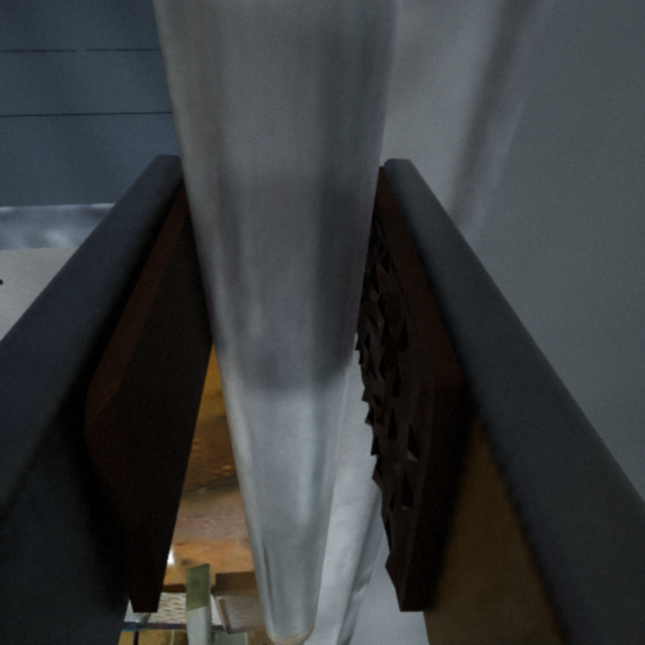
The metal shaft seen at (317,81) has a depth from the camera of 47 mm.
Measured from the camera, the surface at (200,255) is 70 mm away.
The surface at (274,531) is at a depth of 130 mm.
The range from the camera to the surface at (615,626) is 27 mm.
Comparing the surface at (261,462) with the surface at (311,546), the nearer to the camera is the surface at (261,462).
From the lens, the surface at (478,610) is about 39 mm away.
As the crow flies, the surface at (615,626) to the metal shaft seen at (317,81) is 39 mm.
